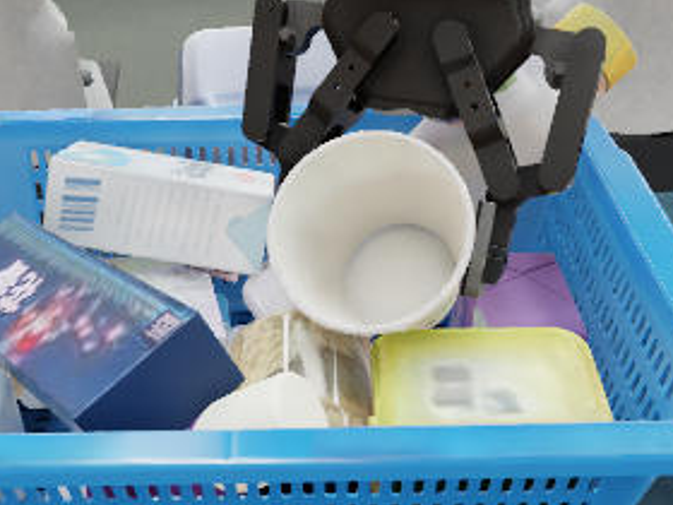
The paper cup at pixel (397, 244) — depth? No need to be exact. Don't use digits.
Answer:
Forty-one centimetres.
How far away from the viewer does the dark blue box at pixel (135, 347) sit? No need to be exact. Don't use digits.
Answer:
Thirty centimetres.
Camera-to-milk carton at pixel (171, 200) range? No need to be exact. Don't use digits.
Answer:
Forty-two centimetres.
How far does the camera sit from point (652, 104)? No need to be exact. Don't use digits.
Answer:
Sixty-nine centimetres.
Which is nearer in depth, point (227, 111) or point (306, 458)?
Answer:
Point (306, 458).
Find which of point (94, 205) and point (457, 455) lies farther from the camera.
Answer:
Point (94, 205).
